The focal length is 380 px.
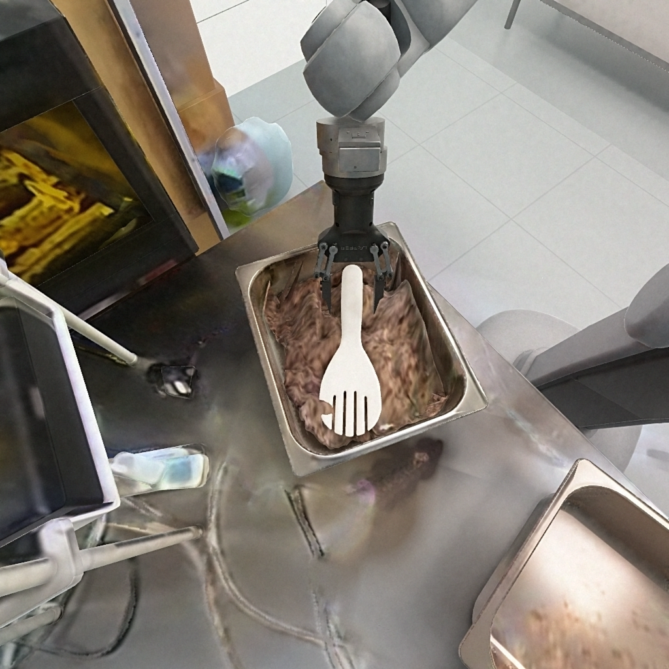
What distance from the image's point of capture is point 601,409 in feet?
2.782

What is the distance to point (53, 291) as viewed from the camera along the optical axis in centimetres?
56.9

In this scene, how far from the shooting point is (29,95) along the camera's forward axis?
0.385m

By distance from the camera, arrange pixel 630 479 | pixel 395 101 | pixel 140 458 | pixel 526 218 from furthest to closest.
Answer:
pixel 395 101 > pixel 526 218 > pixel 630 479 > pixel 140 458

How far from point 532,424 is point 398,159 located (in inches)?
63.91

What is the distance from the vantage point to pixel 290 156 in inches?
61.66

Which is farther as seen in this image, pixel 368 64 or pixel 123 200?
pixel 123 200

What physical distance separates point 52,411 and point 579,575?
637 mm

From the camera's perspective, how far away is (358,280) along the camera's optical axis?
60.5 centimetres

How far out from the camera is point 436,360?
1.901ft

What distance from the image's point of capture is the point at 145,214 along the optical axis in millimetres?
592

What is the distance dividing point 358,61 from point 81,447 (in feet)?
1.400

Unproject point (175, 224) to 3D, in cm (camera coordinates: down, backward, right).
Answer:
(-18.2, -62.3, -26.2)

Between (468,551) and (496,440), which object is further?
(496,440)

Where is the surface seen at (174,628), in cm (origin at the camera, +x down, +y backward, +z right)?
(37.4, -48.0, -20.3)

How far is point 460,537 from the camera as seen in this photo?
1.686ft

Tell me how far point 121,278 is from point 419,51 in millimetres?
546
